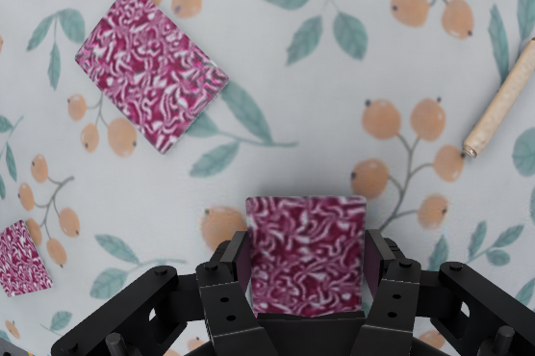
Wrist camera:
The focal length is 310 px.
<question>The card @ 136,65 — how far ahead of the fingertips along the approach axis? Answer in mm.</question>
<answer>approximately 15 mm</answer>
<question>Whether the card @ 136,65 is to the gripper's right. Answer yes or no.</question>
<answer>no</answer>
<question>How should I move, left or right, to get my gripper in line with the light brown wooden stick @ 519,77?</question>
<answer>right</answer>
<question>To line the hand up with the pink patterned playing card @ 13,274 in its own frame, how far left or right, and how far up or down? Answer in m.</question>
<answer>left by 0.248 m, then down by 0.054 m</answer>
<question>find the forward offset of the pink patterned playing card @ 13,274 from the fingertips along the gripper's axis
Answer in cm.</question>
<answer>approximately 1.7 cm</answer>
